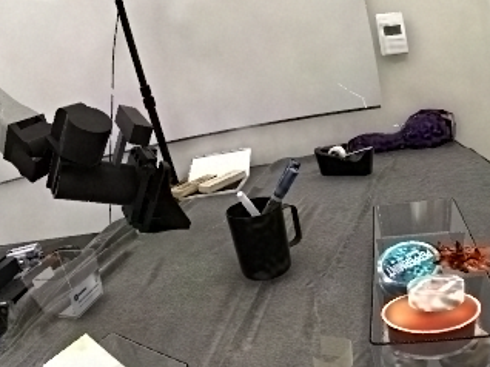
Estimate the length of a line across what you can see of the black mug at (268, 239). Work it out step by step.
True span ≈ 12.7 cm
Endpoints: (257, 197), (278, 277)
Span in the image = √((278 − 257)² + (277 − 197)²) = 83 px
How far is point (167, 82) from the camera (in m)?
1.22
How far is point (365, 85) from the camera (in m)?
1.12
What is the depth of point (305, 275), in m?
0.58
